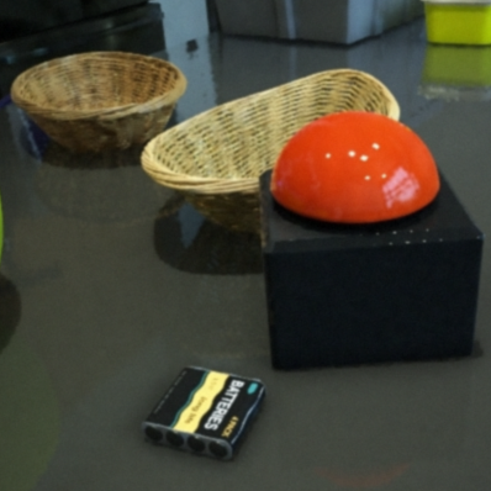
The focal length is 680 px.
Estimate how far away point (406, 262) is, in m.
0.321
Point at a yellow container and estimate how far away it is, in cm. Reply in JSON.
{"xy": [462, 9], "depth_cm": 90.7}
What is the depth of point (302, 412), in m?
0.323
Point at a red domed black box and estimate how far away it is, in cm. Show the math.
Position in the image: (363, 265)
Edges: (363, 111), (381, 362)
Span in pixels = √((381 − 363)² + (362 − 111)²) = 252 px
Physical span ≈ 12.7 cm
Depth = focal length × physical span / span in pixels = 680 × 12.7 / 252 = 34.3 cm
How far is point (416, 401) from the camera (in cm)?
32.4
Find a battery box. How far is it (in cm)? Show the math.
Position in the image: (212, 429)
Edges: (160, 399), (250, 421)
Span in pixels = √((250 − 160)² + (421 − 399)²) = 93 px
Physical span ≈ 4.4 cm
Depth = focal length × physical span / span in pixels = 680 × 4.4 / 93 = 32.2 cm
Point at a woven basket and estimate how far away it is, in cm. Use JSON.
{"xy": [241, 209], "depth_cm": 44.0}
